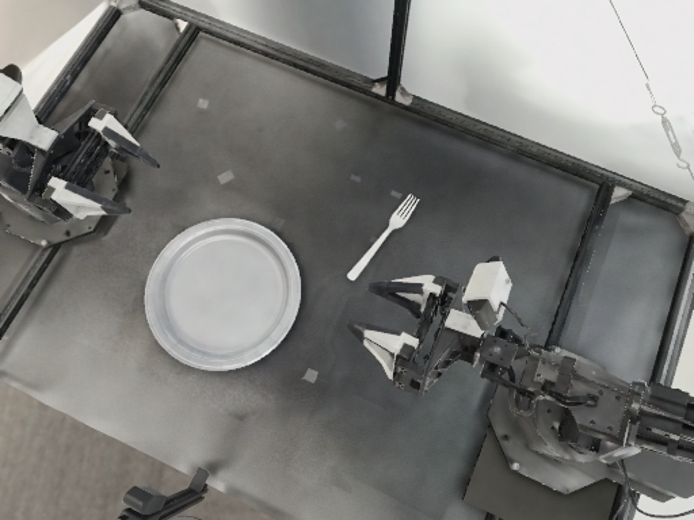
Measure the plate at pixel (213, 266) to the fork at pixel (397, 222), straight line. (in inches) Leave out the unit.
13.1

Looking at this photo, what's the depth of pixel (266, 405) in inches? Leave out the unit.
33.7

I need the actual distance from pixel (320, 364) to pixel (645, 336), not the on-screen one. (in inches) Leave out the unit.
21.4

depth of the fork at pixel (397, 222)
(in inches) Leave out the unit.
36.9

